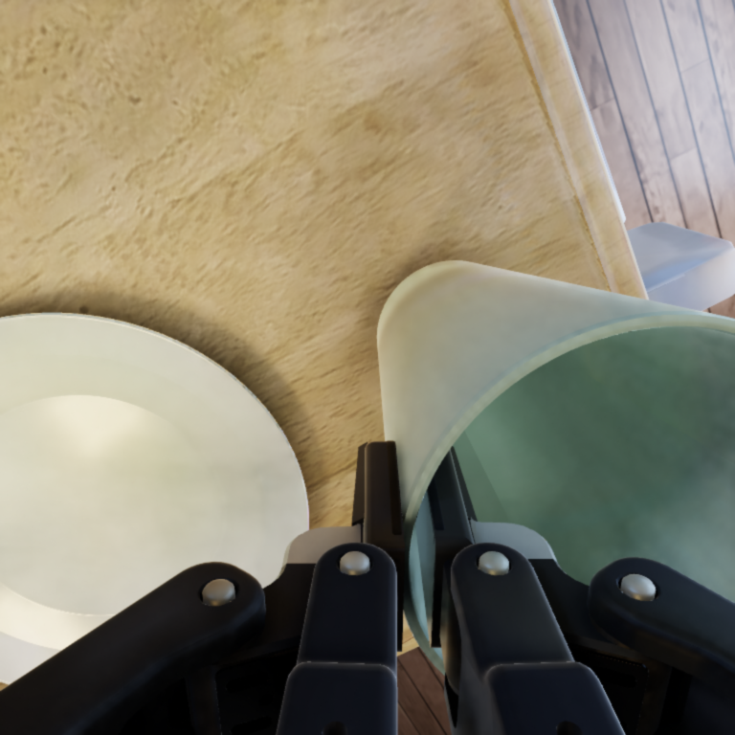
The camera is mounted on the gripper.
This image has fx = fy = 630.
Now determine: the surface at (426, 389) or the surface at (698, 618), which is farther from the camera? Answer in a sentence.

It's the surface at (426, 389).

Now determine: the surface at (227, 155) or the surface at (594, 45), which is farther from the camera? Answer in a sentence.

It's the surface at (594, 45).

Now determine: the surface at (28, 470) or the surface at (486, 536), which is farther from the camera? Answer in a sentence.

It's the surface at (28, 470).

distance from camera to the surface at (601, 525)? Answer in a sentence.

Its depth is about 16.7 centimetres.

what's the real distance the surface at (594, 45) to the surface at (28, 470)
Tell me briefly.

Somewhere around 108.3 centimetres.

